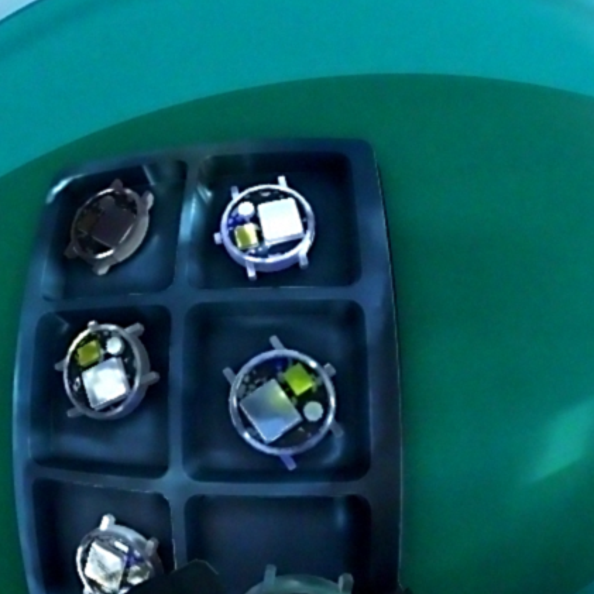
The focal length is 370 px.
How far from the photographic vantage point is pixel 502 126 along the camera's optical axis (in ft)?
0.592

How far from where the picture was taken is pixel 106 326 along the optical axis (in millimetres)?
128

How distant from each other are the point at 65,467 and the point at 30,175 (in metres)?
0.166

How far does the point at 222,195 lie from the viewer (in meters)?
0.157

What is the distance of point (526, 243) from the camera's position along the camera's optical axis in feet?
0.509

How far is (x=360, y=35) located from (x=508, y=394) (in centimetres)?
23.2

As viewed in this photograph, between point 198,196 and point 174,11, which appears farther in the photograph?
point 174,11

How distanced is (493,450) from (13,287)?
23.6 cm

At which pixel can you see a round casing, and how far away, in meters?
(114,234), 0.140 meters

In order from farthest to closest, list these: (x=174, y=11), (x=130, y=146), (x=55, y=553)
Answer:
(x=174, y=11)
(x=130, y=146)
(x=55, y=553)

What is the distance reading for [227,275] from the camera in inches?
5.71

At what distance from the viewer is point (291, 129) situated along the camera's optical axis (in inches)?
6.82

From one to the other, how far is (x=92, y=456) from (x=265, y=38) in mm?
254

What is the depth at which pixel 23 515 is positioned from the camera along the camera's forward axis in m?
0.100

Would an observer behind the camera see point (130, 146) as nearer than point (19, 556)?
No

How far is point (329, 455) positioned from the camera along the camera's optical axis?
12.3 cm

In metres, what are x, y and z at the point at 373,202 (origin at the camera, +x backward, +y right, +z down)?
(-0.141, 0.030, -0.038)

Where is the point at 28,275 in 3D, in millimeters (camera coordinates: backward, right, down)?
(-133, -118, -14)
